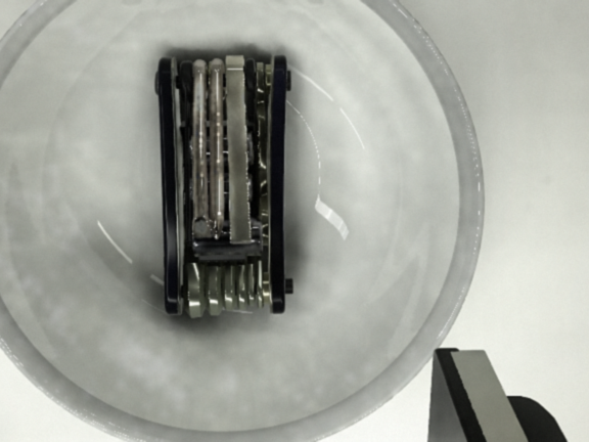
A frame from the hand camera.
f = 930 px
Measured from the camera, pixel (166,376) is 12.1 inches away.
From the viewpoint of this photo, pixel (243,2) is 11.9 inches away.
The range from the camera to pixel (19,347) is 10.7 inches.
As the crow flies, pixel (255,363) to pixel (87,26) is 4.9 inches.
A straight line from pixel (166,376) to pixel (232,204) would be 2.4 inches long.
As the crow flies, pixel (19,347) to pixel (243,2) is 5.1 inches.
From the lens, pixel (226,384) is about 12.2 inches away.
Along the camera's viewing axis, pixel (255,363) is 12.5 inches out.
